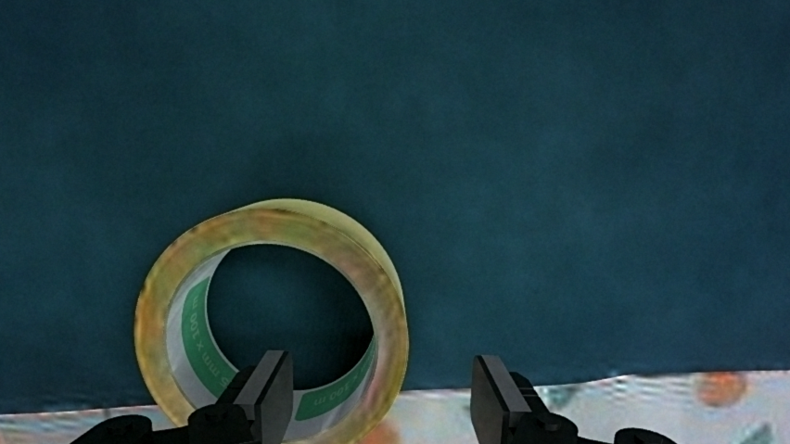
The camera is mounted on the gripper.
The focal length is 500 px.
Aligning the TCP with point (27, 377) requires a shift to the left.
Point (27, 377) lies ahead of the gripper tips, along the gripper axis, by 7 cm.
